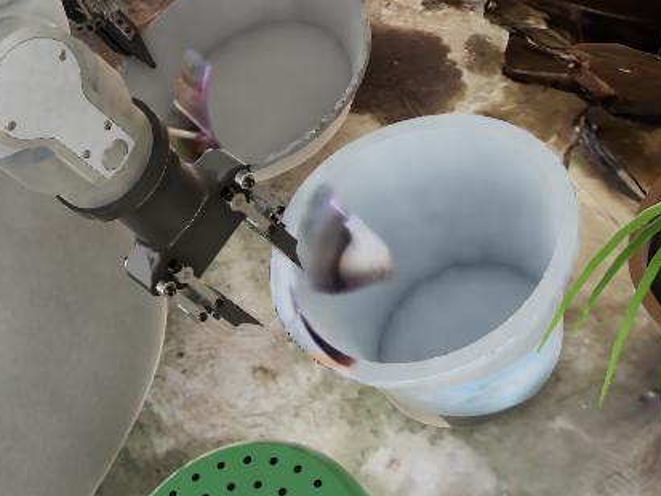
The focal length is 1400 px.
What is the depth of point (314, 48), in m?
1.267
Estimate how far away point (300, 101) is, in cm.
124.2
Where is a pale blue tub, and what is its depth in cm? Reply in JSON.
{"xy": [388, 279], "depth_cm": 111.9}
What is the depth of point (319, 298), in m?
1.046
